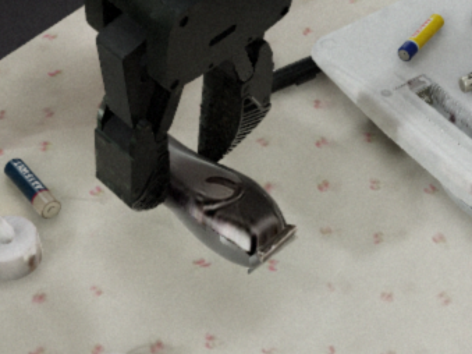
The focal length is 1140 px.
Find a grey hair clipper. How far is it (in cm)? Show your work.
Pixel: (236, 222)
Edge pixels: (196, 239), (240, 172)
Span in pixels = √((240 - 196)² + (239 - 172)²) = 80 px
Real span ≈ 4.2 cm
Distance from the camera = focal length × real span / span in pixels = 1140 × 4.2 / 80 = 59.9 cm
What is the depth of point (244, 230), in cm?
58.0
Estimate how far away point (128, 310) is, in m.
0.647
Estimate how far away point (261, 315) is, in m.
0.638
